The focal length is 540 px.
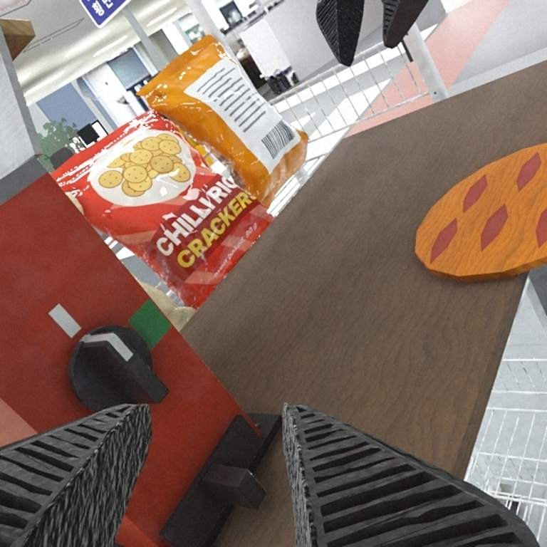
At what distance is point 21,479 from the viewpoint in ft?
0.239

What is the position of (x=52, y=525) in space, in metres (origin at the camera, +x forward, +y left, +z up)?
(0.066, 0.027, -0.031)

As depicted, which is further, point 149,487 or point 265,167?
point 265,167

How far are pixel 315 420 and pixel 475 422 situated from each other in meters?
0.170

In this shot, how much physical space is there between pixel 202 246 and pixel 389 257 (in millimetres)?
227

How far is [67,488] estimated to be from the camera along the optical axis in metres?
0.071

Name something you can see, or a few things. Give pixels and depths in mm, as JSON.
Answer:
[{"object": "black sliding tray", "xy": [220, 476], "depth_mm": 250}, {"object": "orange snack bag", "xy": [198, 80], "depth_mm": 656}, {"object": "snack rack", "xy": [433, 87], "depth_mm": 628}]

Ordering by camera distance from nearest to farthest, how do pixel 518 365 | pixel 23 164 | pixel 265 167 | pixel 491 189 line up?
pixel 23 164 → pixel 491 189 → pixel 265 167 → pixel 518 365

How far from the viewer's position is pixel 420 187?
17.84 inches

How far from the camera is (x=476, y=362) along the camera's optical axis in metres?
0.259

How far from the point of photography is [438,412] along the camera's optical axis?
247mm

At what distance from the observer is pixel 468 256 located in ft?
1.064

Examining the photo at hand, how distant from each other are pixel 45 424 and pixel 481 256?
247 mm

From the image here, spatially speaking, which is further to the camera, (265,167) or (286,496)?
(265,167)

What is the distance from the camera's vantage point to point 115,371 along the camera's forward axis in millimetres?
223

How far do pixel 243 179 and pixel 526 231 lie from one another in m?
0.403

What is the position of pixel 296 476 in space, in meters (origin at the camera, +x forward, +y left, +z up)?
(0.086, -0.004, -0.032)

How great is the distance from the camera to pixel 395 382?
278 mm
